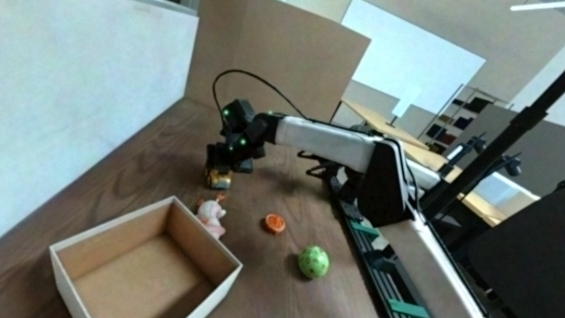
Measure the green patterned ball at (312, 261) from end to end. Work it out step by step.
Physical span ≈ 6.3 cm
Edges: (298, 261), (327, 261)
Span in the image = 327 − 298 = 29 px
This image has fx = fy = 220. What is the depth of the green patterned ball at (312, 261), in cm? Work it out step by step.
Depth = focal length × physical span ÷ span in the image = 220 × 6.3 ÷ 29 = 47.8 cm
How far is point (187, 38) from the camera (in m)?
0.93
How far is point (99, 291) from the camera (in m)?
0.34
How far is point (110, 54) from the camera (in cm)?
47.0
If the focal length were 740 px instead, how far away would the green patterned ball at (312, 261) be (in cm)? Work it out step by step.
Depth = focal length × physical span ÷ span in the image = 740 × 6.3 ÷ 29 = 160.8 cm
